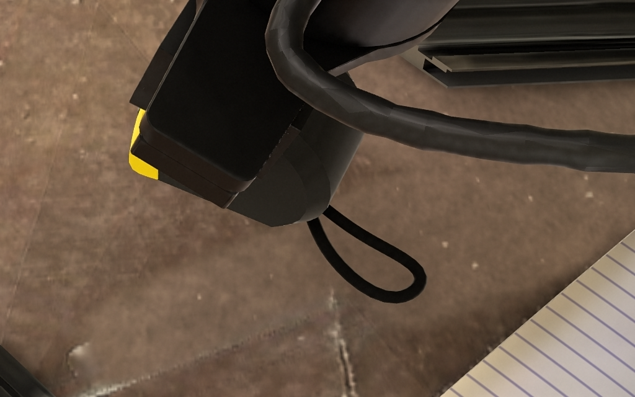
the point at [306, 57] further from lens than the point at [324, 241]
(yes/no)
no
What's the distance between the point at [619, 4] and the point at [261, 68], in mm? Leave out the unit.
256
the depth at the point at [262, 204], in mm? Leave out the unit.
419
The point at [261, 68] — depth, in mm? Leave out the unit.
309
Please tell me the depth of the point at [619, 4] as seen from the camera. (Unit: mm) Leave out the unit.
530
What is the distance between the camera and the point at [521, 44], in mm? Leave out the unit.
520
Work out how far the point at [521, 44] is from the point at [410, 109]. (Unit: mm) Leave out the unit.
270
